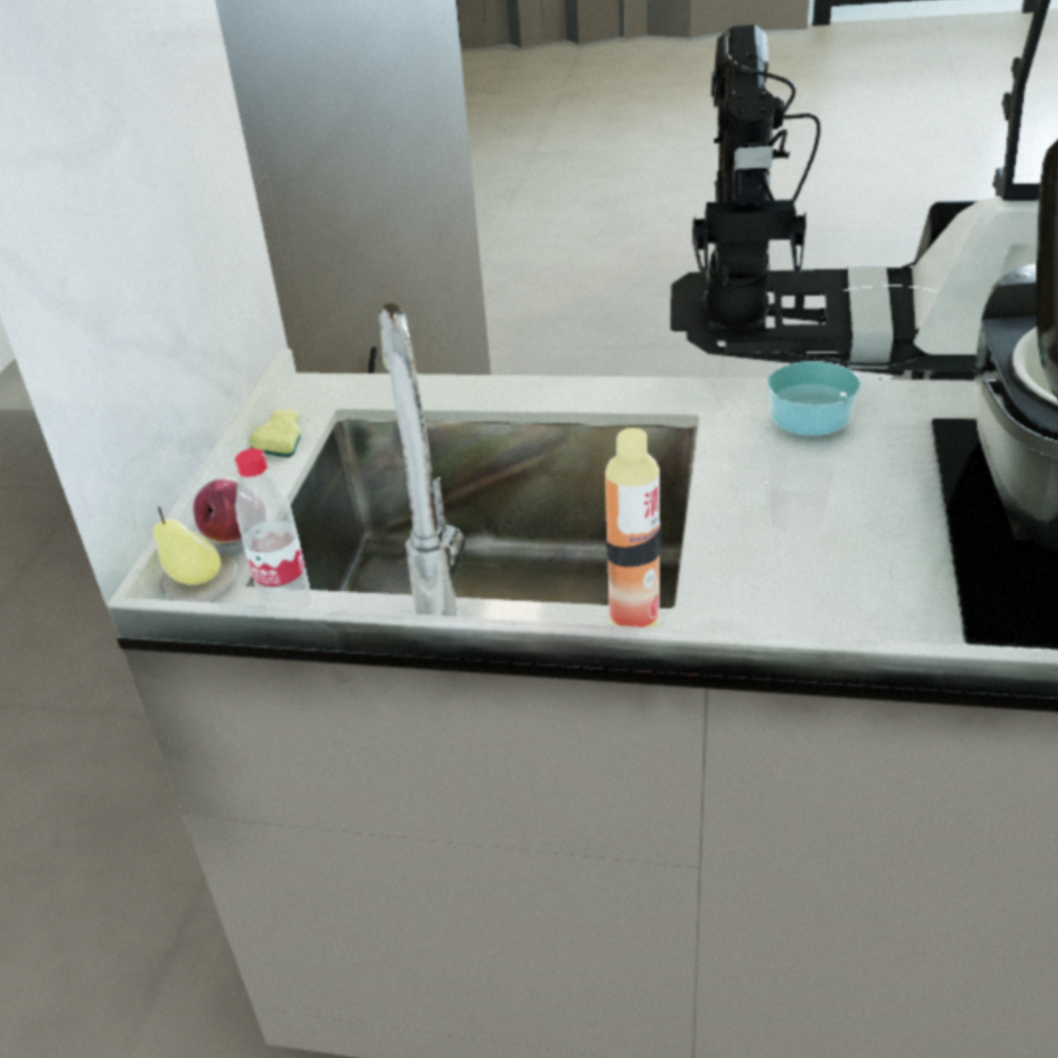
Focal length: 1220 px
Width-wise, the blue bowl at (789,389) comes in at 0.10 meters.
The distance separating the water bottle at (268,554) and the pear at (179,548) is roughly 0.14 meters.
